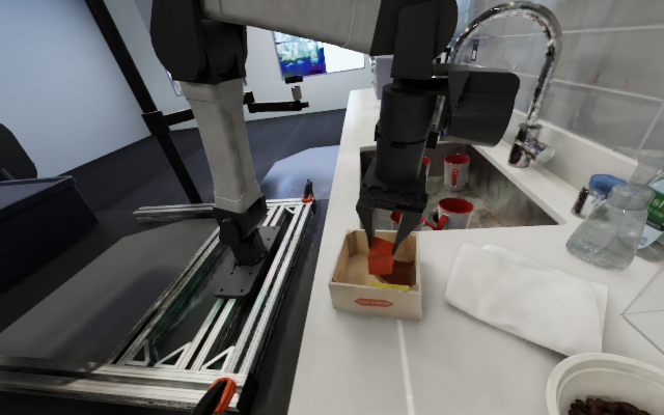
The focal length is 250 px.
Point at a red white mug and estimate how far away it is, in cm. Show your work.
Pixel: (453, 177)
Edge pixels: (457, 153), (457, 188)
Apparent size = 188 - 153 = 35 px
Real size ~ 13.7 cm
Distance = focal length * real size / apparent size = 250 * 13.7 / 35 = 97.9 cm
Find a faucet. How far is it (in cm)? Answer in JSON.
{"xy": [547, 17], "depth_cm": 51.9}
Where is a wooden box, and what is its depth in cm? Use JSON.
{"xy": [352, 281], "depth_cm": 43.1}
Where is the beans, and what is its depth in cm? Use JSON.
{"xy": [593, 407], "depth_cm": 24.2}
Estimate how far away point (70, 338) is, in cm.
46.3
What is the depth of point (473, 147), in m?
0.902
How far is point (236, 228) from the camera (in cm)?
41.9
